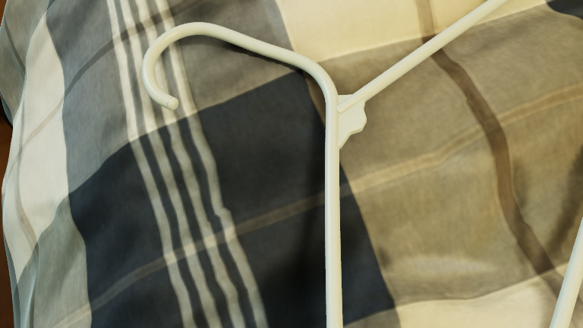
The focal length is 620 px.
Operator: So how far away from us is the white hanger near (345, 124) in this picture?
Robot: 30.1 centimetres
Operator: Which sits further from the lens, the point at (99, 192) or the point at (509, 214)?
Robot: The point at (99, 192)
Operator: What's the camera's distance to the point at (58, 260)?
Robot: 38.4 centimetres
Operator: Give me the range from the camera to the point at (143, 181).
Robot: 33.9 centimetres
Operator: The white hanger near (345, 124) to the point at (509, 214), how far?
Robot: 9.0 centimetres
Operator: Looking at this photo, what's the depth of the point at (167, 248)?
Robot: 32.1 centimetres
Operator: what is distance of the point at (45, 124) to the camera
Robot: 42.4 centimetres
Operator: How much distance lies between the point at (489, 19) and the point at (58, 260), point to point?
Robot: 29.2 centimetres
